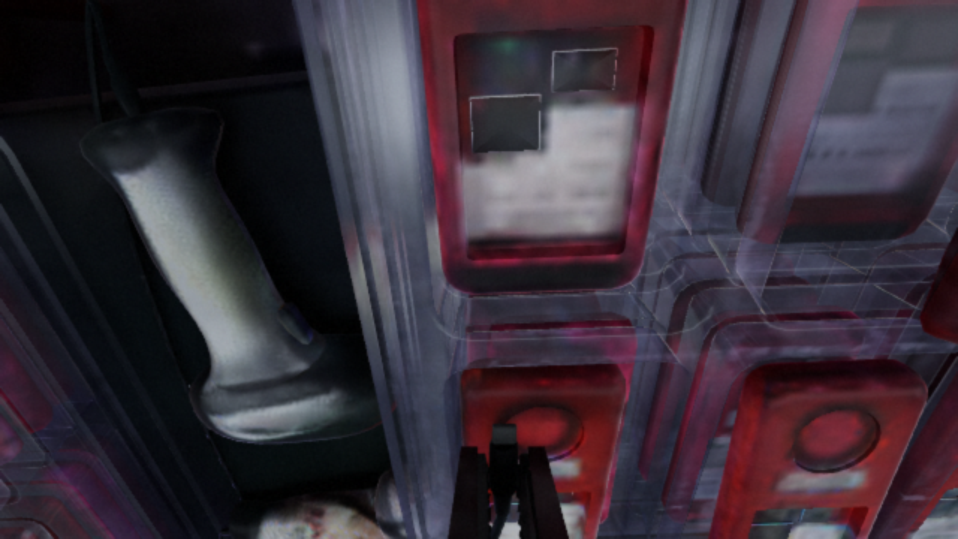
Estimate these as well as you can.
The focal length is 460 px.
Operator: Left or right of the claw is the filled tray located at (78, 369)?
Robot: Left.
Operator: To aim straight at the scanner located at (151, 160), how far up or down in the end effector's frame should the gripper travel?
Robot: 6.7 cm up.
Operator: Measure the sideways offset of the scanner located at (151, 160) from the jaws.
Robot: 11.9 cm left.
Operator: Advance the TCP 5 cm along its approach direction: would it remain short of the filled tray located at (78, 369)? Return a boolean.
Robot: True
